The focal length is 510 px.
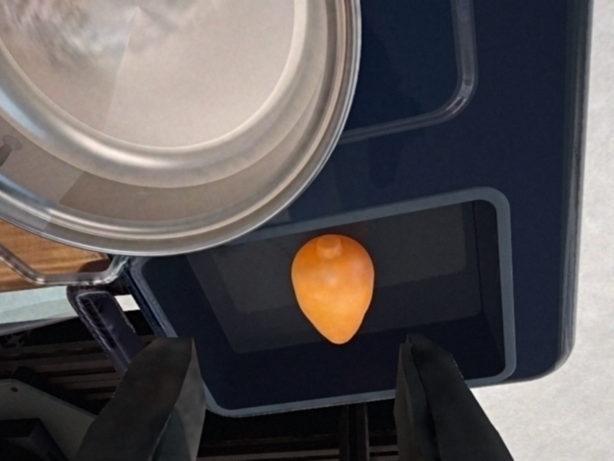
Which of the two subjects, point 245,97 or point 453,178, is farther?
point 453,178

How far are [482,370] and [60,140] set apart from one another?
0.182m

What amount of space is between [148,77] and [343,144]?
0.059 meters

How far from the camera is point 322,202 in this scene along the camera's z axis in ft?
0.550

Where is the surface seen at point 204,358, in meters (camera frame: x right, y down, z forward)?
(-0.046, 0.057, 0.226)

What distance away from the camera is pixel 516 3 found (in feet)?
0.426

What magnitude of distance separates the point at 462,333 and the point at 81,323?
28.2 centimetres

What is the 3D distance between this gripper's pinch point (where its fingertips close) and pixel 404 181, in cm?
6.8

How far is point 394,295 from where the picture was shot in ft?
0.765

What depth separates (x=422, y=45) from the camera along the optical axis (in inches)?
5.29

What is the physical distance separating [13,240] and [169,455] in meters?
0.180

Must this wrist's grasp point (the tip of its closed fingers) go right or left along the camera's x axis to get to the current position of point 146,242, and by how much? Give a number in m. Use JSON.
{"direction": "left", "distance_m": 0.037}

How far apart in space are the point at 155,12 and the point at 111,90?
0.080ft

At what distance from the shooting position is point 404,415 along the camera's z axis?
0.111 m

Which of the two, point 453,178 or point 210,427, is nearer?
point 453,178

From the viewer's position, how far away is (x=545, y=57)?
0.137 meters

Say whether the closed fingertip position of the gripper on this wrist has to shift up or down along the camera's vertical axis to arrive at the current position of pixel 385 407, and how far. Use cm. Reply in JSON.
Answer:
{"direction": "down", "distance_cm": 11.2}

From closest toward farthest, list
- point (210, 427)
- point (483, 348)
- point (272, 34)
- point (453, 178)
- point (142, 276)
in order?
point (272, 34) < point (453, 178) < point (142, 276) < point (483, 348) < point (210, 427)

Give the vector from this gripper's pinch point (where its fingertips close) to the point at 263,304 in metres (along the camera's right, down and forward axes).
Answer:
(-0.018, 0.000, 0.109)

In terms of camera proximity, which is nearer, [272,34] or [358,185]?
[272,34]

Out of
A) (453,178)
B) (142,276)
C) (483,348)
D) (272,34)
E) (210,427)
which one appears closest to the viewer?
(272,34)

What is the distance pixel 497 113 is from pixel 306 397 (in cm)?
14.7

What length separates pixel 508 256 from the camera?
0.175m

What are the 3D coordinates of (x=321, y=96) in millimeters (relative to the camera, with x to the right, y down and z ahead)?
(3, -27, 104)

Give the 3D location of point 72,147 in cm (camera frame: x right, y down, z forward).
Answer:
(-6.4, -2.3, 14.0)

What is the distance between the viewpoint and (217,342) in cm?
24.3

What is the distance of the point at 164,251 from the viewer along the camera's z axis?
12.4cm
